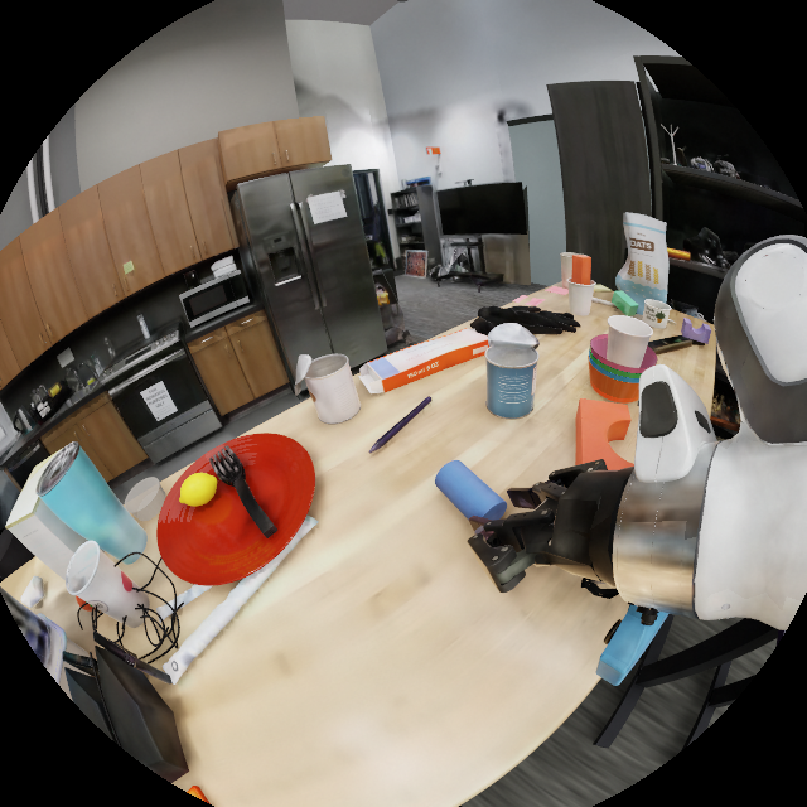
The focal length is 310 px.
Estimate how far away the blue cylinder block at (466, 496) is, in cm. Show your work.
Real size ≈ 3.8 cm
Opposite edges: (457, 508), (482, 480)
Size in the image = √((482 − 457)² + (508 − 480)²) = 38 px
Depth = focal length × real size / size in the image = 310 × 3.8 / 38 = 31.0 cm
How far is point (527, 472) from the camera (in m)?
0.34
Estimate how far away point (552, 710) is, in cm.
13.2
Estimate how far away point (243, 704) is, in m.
0.15
